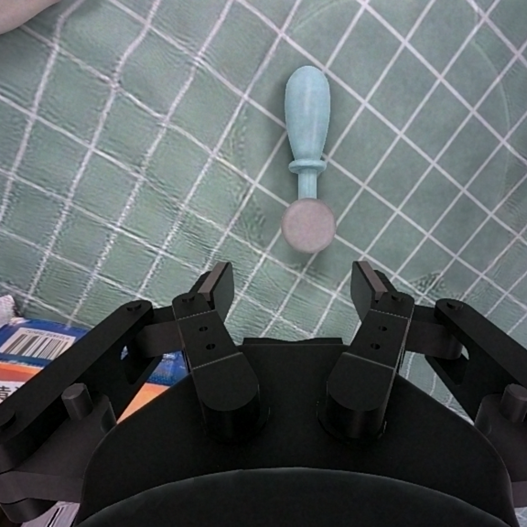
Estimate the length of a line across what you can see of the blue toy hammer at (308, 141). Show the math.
True span ~ 12.4 cm
Opposite edges: (308, 65), (308, 253)
Apparent span = 253 - 65 = 188 px
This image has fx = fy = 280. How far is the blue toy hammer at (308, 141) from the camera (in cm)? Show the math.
Distance = focal length * true span / apparent span = 280 * 12.4 / 188 = 18.5 cm
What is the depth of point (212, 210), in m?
0.227
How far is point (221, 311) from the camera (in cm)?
13.0
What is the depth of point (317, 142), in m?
0.192
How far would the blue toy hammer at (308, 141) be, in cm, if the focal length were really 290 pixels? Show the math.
Distance = focal length * true span / apparent span = 290 * 12.4 / 188 = 19.1 cm
